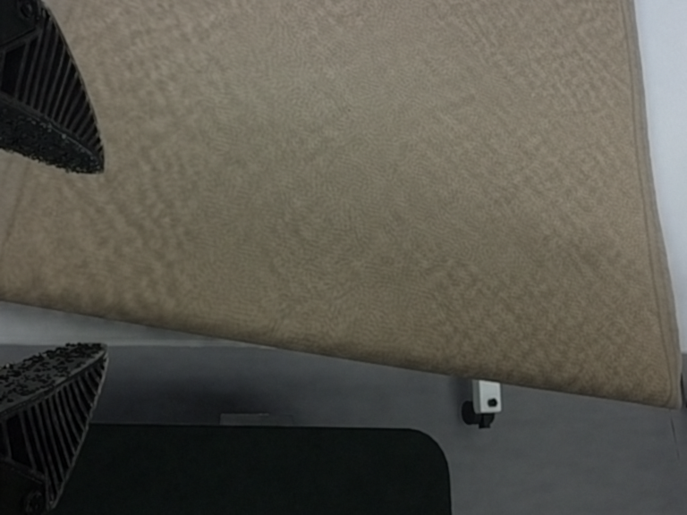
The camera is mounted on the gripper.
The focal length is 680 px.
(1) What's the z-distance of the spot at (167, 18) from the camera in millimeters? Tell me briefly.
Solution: Roughly 296mm from the viewpoint.
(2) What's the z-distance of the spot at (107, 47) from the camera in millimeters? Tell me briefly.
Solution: Roughly 280mm from the viewpoint.
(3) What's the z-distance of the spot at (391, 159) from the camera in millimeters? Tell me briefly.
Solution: Roughly 322mm from the viewpoint.
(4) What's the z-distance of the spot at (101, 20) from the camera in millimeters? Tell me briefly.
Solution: Roughly 283mm from the viewpoint.
